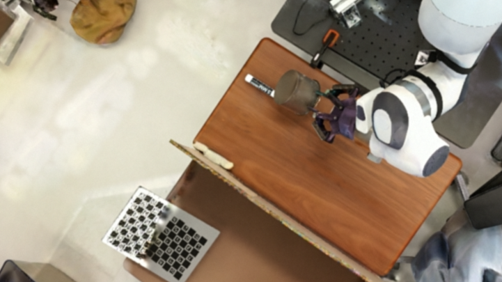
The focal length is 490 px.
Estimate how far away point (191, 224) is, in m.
1.37
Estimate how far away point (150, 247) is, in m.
1.38
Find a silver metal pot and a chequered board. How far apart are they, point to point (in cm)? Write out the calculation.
Silver metal pot: pixel (292, 95), depth ≈ 112.3 cm
Chequered board: pixel (152, 226), depth ≈ 138.1 cm
Difference in the image plane ≈ 49.7 cm
Depth difference = 138.1 − 112.3 = 25.8 cm
Straight-line distance = √(difference in the image plane² + depth difference²) = √(49.7² + 25.8²) = 56.0 cm
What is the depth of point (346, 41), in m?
1.26
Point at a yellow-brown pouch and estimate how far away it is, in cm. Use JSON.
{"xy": [101, 24], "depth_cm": 207.5}
